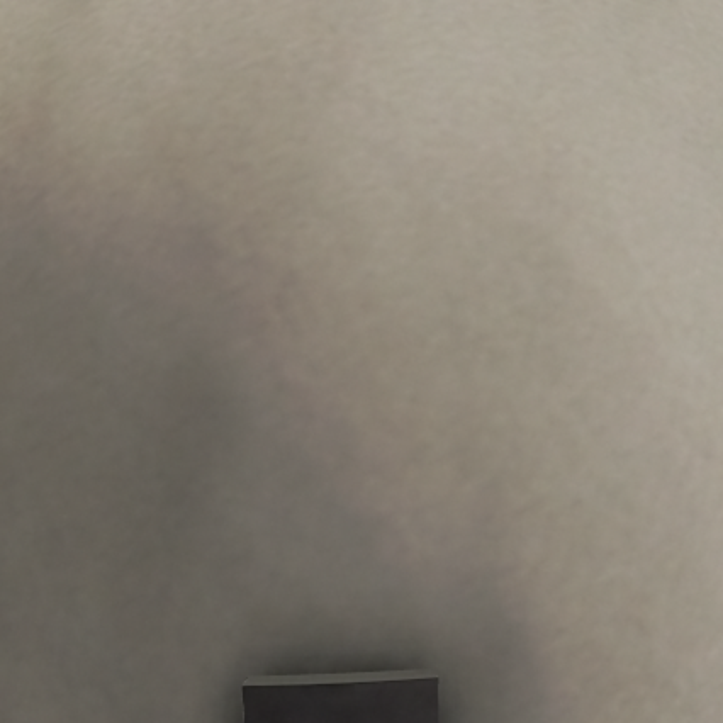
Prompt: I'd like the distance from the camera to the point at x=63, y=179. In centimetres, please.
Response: Estimated at 11.1cm.

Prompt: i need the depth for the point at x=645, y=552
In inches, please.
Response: I'd say 3.8in.

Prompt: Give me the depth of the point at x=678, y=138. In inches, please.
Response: Somewhere near 4.7in.

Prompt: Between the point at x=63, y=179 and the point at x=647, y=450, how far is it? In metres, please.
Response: approx 0.123m

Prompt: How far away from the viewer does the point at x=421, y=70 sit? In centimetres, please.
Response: It's roughly 11.9cm from the lens.

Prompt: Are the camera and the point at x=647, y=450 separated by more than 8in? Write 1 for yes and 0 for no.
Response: 0

